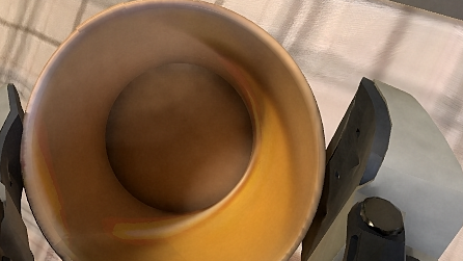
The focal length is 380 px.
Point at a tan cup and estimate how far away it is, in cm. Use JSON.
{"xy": [187, 180], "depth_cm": 18.8}
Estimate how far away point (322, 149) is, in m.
0.11
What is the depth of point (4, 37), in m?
0.34
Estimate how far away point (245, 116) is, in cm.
19.0
